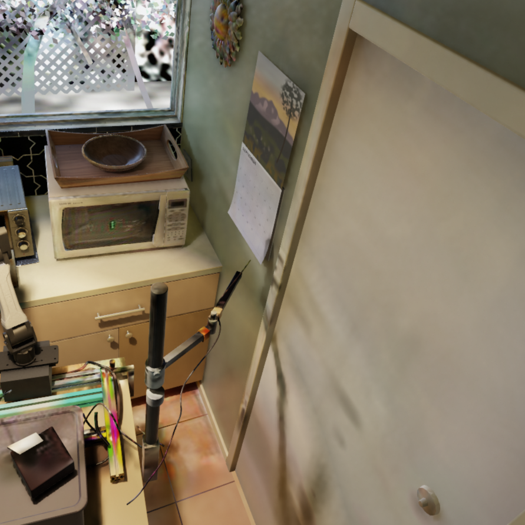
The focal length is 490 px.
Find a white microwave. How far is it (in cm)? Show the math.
Position in the image: (94, 223)
Endpoints: (48, 203), (190, 192)
Span in pixels = sqrt((190 - 48)**2 + (203 - 192)**2) = 142 px
True span ~ 51.8 cm
Distance from the camera = focal length * true span / span in pixels = 490 * 51.8 / 142 = 178.7 cm
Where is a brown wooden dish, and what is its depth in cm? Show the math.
Position in the image: (125, 151)
Endpoints: (81, 152), (146, 152)
Span in pixels = 146 - 81 = 65 px
True span ~ 24.8 cm
Distance from the camera = focal length * true span / span in pixels = 490 * 24.8 / 65 = 187.0 cm
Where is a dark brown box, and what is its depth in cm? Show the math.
Position in the image: (47, 464)
Endpoints: (29, 435), (54, 483)
Span in pixels = sqrt((54 - 29)**2 + (483 - 435)**2) = 54 px
True span ~ 14.1 cm
Distance from the camera = focal length * true span / span in pixels = 490 * 14.1 / 54 = 127.9 cm
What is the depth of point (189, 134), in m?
2.24
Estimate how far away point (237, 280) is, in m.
1.54
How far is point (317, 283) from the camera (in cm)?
139.4
